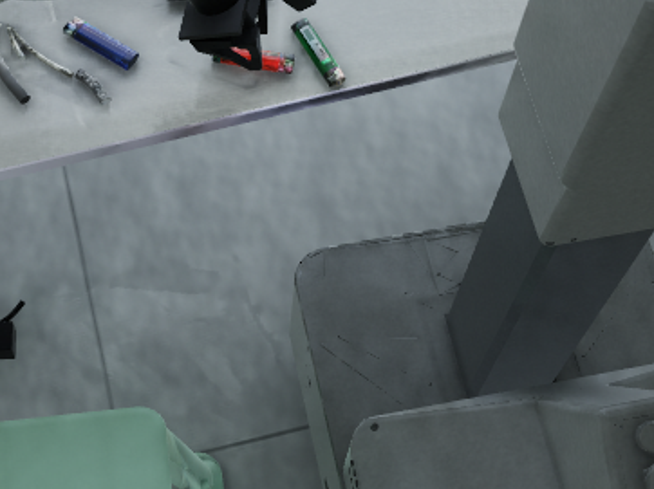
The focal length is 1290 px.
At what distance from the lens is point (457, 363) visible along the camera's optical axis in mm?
1733

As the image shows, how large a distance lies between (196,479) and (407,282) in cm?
38.5

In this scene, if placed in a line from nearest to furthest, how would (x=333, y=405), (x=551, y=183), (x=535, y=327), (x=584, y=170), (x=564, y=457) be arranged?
(x=584, y=170) < (x=551, y=183) < (x=564, y=457) < (x=535, y=327) < (x=333, y=405)

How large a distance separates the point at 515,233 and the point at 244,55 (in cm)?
34.2

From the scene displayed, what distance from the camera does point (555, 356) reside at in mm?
1619

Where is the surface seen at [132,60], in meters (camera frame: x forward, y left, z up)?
(1.331, 0.202, 0.192)

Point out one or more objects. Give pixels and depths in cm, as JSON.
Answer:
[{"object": "blue lighter", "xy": [96, 40], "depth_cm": 133.4}]

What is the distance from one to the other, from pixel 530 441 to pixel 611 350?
0.337 meters

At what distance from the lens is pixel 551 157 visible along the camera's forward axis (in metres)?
1.133

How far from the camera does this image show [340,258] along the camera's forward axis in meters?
1.782

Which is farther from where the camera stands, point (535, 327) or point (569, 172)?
point (535, 327)

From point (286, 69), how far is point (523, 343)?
1.489 ft

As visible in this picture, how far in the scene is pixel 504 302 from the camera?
146.4 centimetres

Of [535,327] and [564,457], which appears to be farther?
[535,327]

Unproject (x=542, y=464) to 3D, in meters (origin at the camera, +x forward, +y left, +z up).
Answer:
(1.450, -0.236, -0.240)

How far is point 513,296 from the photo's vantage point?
1426 millimetres

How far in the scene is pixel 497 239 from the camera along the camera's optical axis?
1447 mm

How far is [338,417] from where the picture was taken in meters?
1.688
